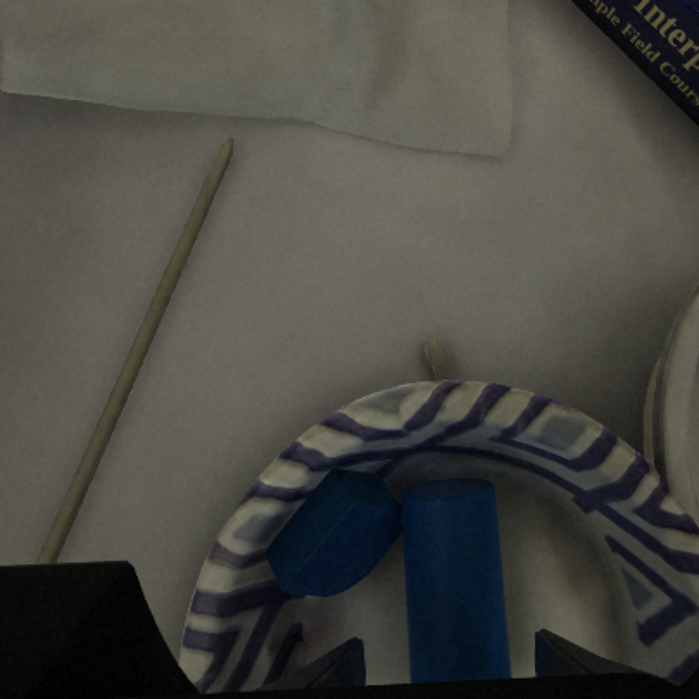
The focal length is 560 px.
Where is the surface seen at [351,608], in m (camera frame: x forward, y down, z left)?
(0.204, 0.080, -0.004)

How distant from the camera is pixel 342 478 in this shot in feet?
0.570

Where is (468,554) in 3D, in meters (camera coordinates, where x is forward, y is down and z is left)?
(0.168, 0.055, -0.036)

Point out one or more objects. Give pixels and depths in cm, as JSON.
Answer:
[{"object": "stick", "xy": [138, 347], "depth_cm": 20.5}, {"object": "white paper towel", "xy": [389, 31], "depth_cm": 20.7}, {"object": "blue block", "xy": [459, 594], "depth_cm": 16.7}]

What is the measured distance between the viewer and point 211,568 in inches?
6.95

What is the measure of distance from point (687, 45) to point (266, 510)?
8.89 inches

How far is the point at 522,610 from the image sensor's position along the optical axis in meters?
0.192

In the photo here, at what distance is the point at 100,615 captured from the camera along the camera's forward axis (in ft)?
0.160

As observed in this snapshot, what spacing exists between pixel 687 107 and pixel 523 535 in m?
0.190

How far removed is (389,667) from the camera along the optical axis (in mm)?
201

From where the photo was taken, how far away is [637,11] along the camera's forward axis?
19.2cm

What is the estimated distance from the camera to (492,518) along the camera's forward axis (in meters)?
0.173

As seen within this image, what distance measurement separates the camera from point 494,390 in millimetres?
162
